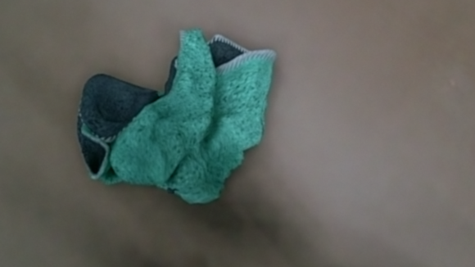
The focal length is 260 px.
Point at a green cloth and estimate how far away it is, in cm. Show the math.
Pixel: (222, 88)
Edges: (82, 90), (263, 132)
Span in the image = sqrt((263 - 82)**2 + (132 - 90)**2) = 186 px
Actual span ~ 13.8 cm
Depth = focal length * actual span / span in the image = 260 * 13.8 / 186 = 19.3 cm
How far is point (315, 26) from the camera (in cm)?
21.3
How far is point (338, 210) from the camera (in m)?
0.196
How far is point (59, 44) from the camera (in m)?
0.210
